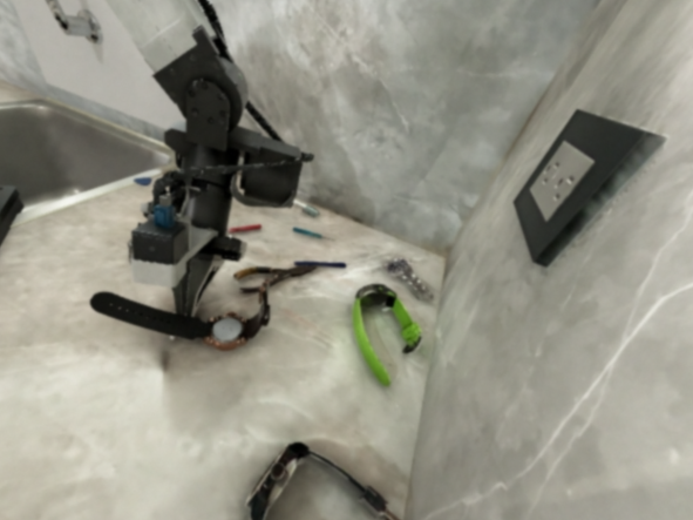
Give me the range from the camera to the bracelet watch at x=398, y=265.
0.445 meters

Give me the range from the camera to the wall socket at x=568, y=200.
0.178 meters

Give me the range from the camera to the cutting pliers at x=292, y=270.
0.402 meters

